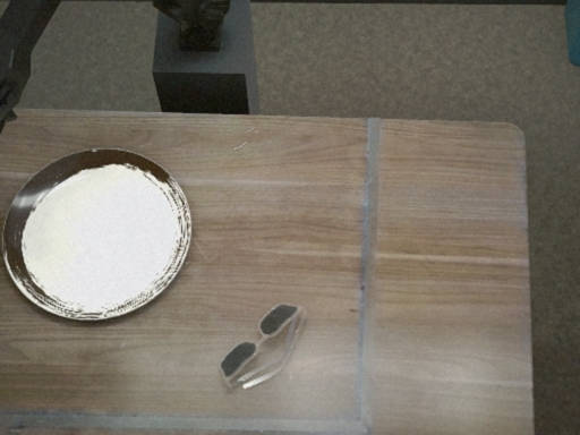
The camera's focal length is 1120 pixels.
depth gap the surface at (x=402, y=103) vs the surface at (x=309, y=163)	1.05 m.
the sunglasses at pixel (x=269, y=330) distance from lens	1.47 m.
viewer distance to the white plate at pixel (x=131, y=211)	1.58 m.
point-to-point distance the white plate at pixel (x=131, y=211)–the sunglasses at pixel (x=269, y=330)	0.27 m.
